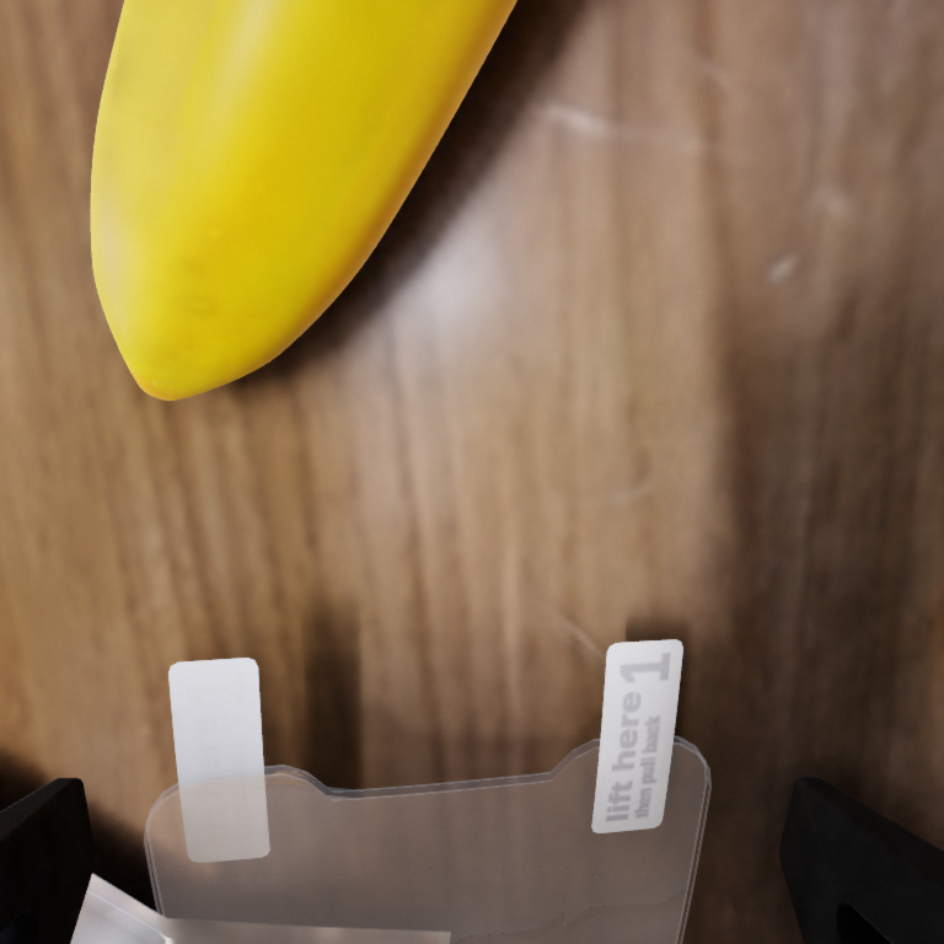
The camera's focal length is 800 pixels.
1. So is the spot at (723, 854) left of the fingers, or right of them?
I'm going with right.
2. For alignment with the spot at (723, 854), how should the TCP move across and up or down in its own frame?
Move 4.1 cm to the right and 1.6 cm down.
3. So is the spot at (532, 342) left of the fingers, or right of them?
I'm going with right.
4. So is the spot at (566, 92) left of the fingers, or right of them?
I'm going with right.
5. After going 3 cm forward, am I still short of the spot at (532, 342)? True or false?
false
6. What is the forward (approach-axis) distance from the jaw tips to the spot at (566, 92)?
Approximately 2.1 cm.
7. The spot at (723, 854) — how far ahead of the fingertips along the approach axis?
Approximately 0.7 cm.
